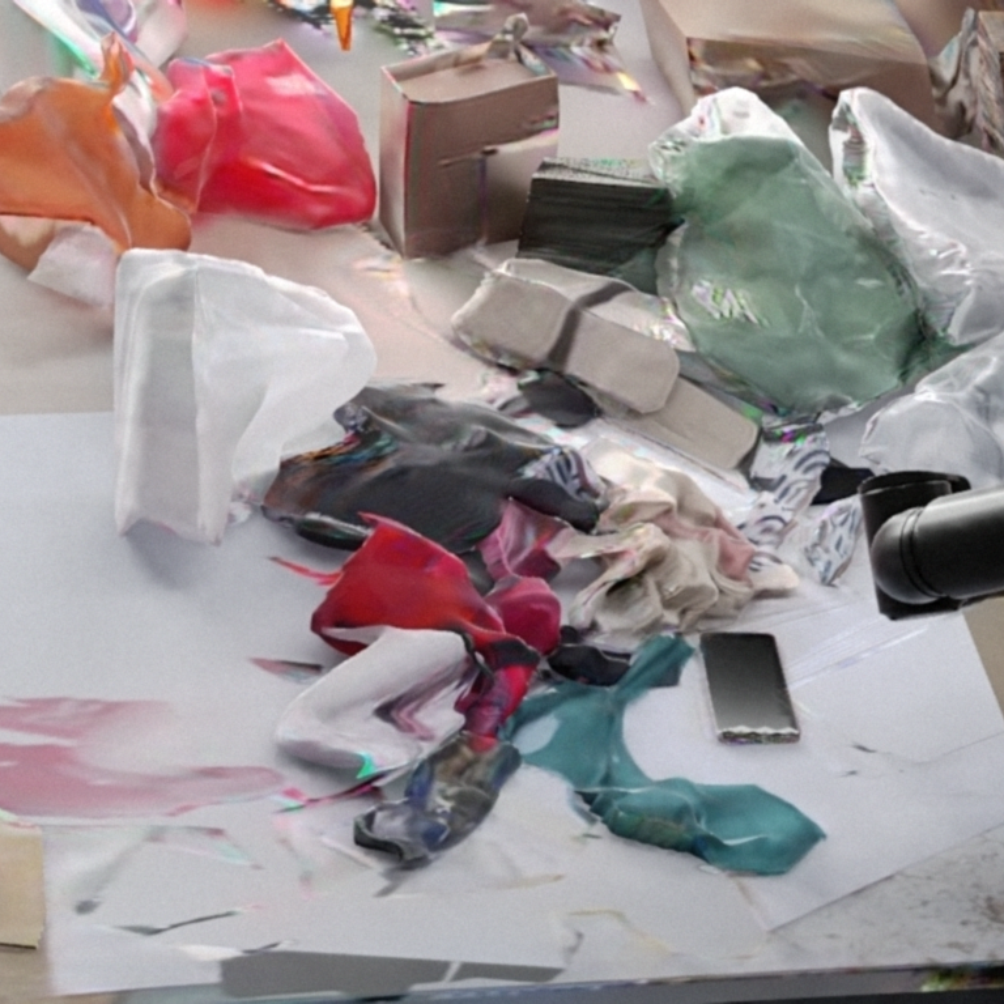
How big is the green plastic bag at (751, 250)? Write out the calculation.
True span ≈ 37.3 cm
Opposite edges: (657, 139), (876, 399)
Span in pixels = √((876 - 657)² + (399 - 139)²) = 340 px
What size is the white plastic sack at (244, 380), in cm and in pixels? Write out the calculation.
True span ≈ 23.3 cm
Opposite edges: (240, 501), (248, 264)
Span in pixels = √((248 - 240)² + (501 - 264)²) = 237 px
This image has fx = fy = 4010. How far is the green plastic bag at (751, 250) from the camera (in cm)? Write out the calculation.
Depth = focal length · true span / span in pixels = 4010 · 37.3 / 340 = 439.9 cm
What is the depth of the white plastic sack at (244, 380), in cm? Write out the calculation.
Depth = focal length · true span / span in pixels = 4010 · 23.3 / 237 = 394.2 cm
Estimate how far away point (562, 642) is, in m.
3.862
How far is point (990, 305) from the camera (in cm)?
416.2
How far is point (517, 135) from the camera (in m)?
4.422
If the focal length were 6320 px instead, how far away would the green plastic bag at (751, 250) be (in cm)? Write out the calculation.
Depth = focal length · true span / span in pixels = 6320 · 37.3 / 340 = 693.3 cm
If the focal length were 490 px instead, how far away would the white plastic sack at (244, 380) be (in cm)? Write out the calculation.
Depth = focal length · true span / span in pixels = 490 · 23.3 / 237 = 48.2 cm
